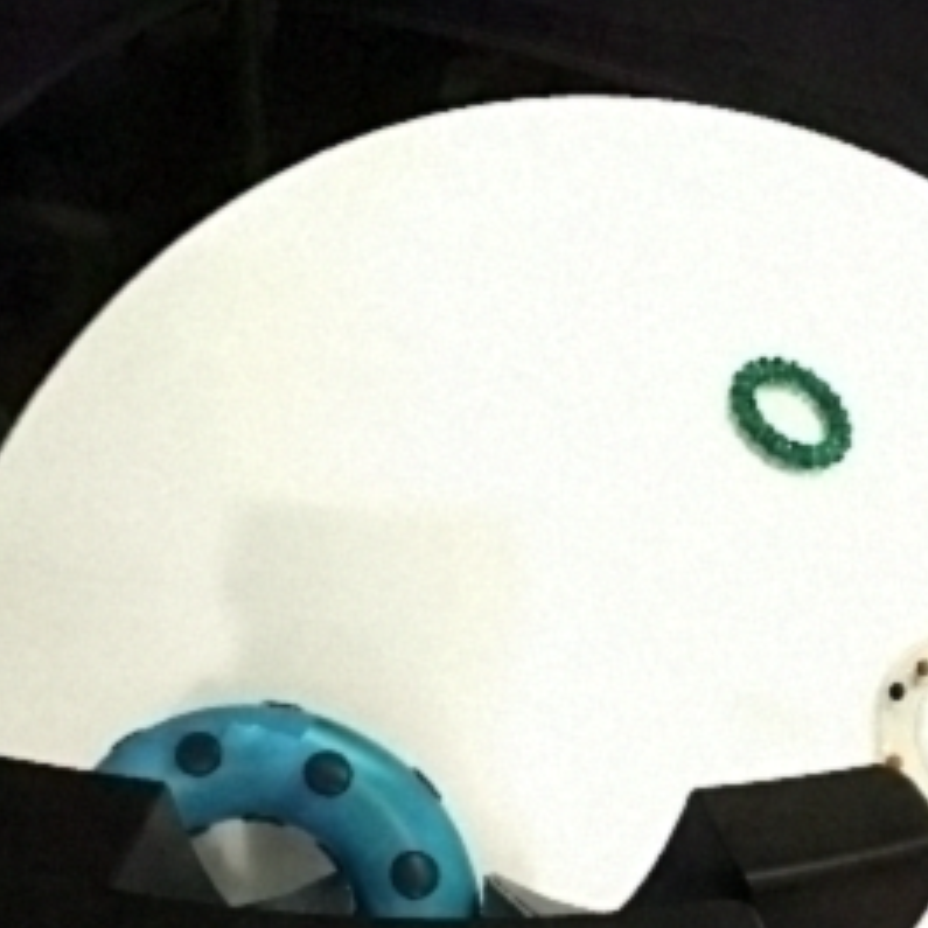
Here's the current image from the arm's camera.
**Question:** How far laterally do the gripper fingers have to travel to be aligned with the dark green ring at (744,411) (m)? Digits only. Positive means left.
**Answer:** -0.144

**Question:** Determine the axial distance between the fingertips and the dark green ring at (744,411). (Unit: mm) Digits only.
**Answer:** 187

